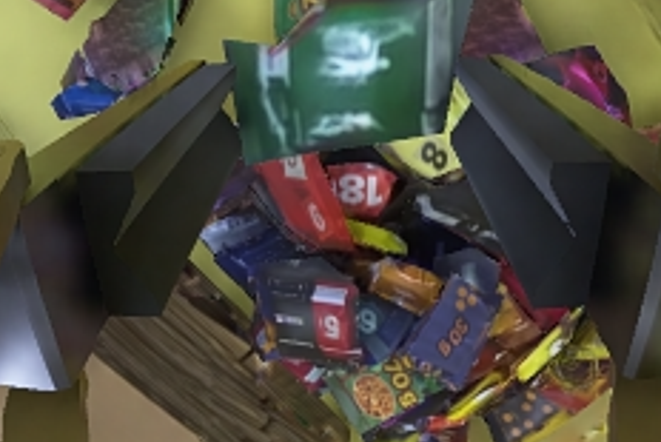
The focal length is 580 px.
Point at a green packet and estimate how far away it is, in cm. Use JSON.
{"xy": [400, 55], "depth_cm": 12.0}
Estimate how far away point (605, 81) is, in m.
0.250
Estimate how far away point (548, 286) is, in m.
0.069
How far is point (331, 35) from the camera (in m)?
0.119
